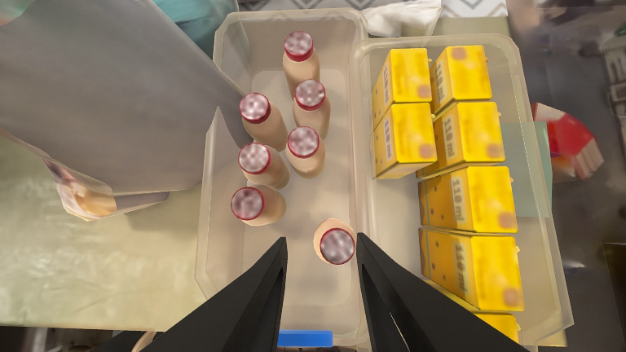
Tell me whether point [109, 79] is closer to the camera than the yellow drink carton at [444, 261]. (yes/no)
yes
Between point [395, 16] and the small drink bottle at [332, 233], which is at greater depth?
point [395, 16]
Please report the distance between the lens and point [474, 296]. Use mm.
145 millimeters
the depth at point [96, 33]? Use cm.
10.5 centimeters
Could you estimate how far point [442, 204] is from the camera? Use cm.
19.0 centimeters
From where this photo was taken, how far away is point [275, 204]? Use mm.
185 millimeters
